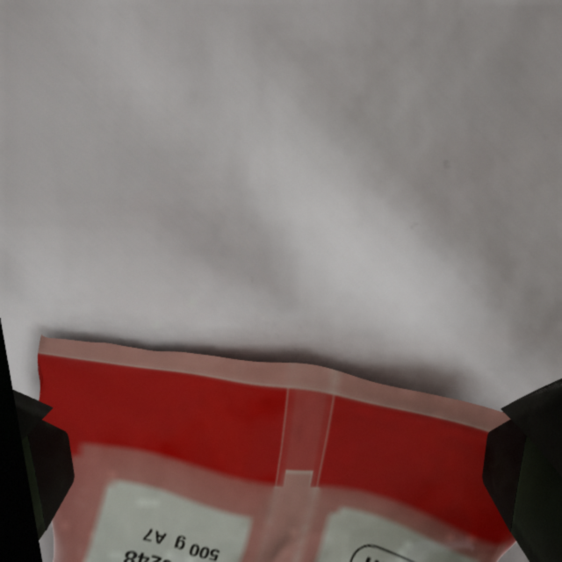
**What's the move from fingertips to the spot at (277,517), per gripper axis in mm?**
Right by 0 mm, down by 60 mm, forward by 42 mm

**need to line the fingers up with the spot at (496,369), which way, left or right?**
Right

**What's the horizontal offset of the spot at (207,536) from the tool tip in this view in mm?**
Left by 22 mm

